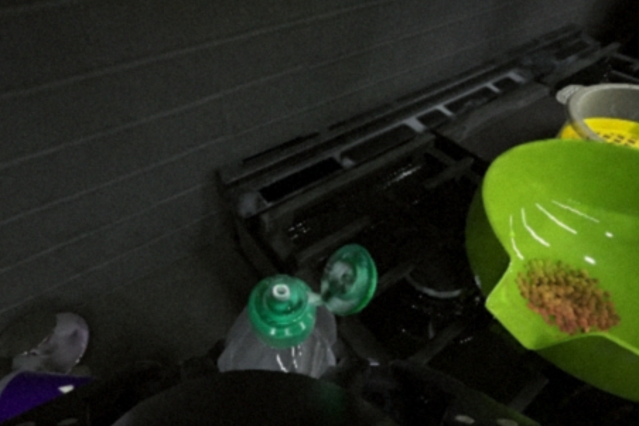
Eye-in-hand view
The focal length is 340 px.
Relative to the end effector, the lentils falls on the right.
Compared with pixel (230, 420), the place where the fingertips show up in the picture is higher.
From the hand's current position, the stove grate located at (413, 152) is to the right.
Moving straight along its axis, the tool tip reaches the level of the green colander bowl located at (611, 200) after 8.7 centimeters.
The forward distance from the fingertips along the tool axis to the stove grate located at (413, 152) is 20.6 centimeters.
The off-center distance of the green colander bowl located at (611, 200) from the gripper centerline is 27.0 centimeters right.
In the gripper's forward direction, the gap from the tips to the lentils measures 7.5 centimeters.
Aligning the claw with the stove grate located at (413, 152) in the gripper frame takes 15.1 centimeters right and 17.2 centimeters up.
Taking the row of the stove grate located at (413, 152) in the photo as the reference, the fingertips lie below it.
